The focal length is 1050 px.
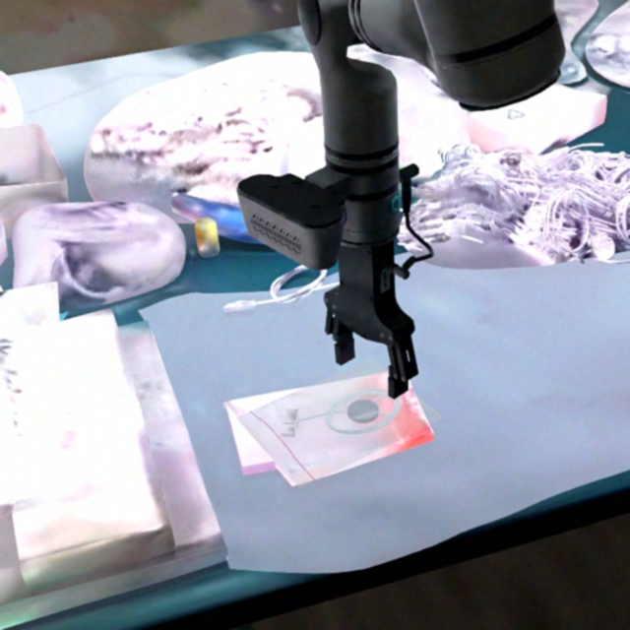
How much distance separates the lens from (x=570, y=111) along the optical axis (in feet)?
4.637

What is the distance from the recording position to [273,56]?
1352 mm

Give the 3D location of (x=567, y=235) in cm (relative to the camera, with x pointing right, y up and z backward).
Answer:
(27.5, 8.6, -114.8)

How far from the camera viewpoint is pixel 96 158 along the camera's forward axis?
1275mm

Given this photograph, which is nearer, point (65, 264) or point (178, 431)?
point (178, 431)

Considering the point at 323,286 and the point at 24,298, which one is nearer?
the point at 24,298

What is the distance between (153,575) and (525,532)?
0.302 metres

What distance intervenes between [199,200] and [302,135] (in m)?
0.144

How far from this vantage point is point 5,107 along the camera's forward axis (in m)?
1.523

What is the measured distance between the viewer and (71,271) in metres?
1.133

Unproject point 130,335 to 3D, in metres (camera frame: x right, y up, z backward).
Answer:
(-0.186, -0.020, -1.063)

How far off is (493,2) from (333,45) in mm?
227

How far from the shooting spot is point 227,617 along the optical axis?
81.1 centimetres

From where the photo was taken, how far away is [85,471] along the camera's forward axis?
85.3cm

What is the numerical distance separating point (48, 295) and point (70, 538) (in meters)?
0.316

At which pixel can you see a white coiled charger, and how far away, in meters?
(250, 303), 1.116 meters

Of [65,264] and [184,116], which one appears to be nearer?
[65,264]

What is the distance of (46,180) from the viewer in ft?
4.565
